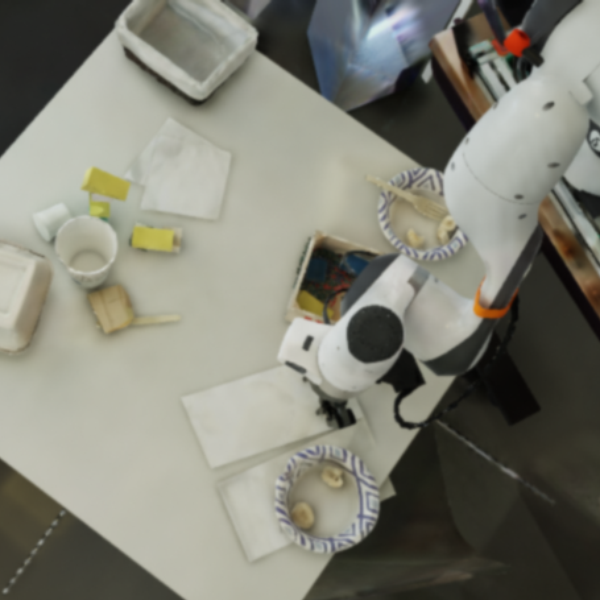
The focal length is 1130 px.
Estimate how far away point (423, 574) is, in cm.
173.2
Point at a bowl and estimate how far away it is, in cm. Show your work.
Pixel: (400, 219)
Edges: (378, 212), (455, 252)
Size in the image = √((455 − 378)² + (252 − 212)²) = 87 px
Actual size ≈ 13.3 cm
Depth = focal length × actual size ÷ size in the image = 1130 × 13.3 ÷ 87 = 172.7 cm
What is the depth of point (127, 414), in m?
1.662
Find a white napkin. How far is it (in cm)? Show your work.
Pixel: (183, 156)
Edges: (141, 155), (222, 202)
Size in the image = √((222 − 141)² + (202 − 155)²) = 94 px
Actual size ≈ 14.8 cm
Depth = focal length × actual size ÷ size in the image = 1130 × 14.8 ÷ 94 = 177.9 cm
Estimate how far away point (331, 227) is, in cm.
176.6
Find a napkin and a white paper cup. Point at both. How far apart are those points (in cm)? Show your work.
Napkin: pixel (280, 398), depth ≈ 168.4 cm
White paper cup: pixel (75, 252), depth ≈ 170.9 cm
Gap in the image plane ≈ 37.8 cm
Depth gap = 170.9 − 168.4 = 2.5 cm
Total distance = √(gap in the image plane² + depth gap²) = √(37.8² + 2.5²) = 37.9 cm
